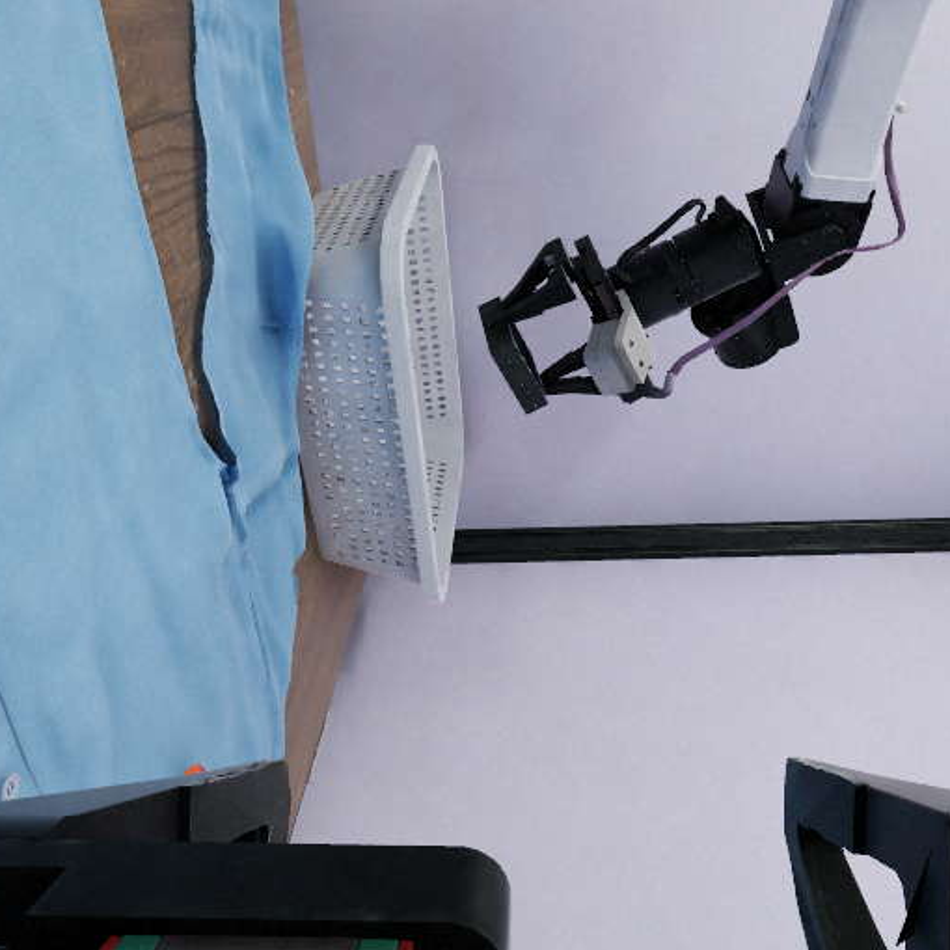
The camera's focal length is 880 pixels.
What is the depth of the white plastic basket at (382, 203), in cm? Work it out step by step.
Real span ≈ 33.6 cm
Edges: (358, 180), (393, 577)
Span in pixels = √((393 - 358)² + (577 - 180)²) = 399 px
Depth = focal length × real span / span in pixels = 880 × 33.6 / 399 = 74.1 cm
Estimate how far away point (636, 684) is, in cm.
85.3
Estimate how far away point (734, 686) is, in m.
0.848
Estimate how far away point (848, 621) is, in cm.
92.7
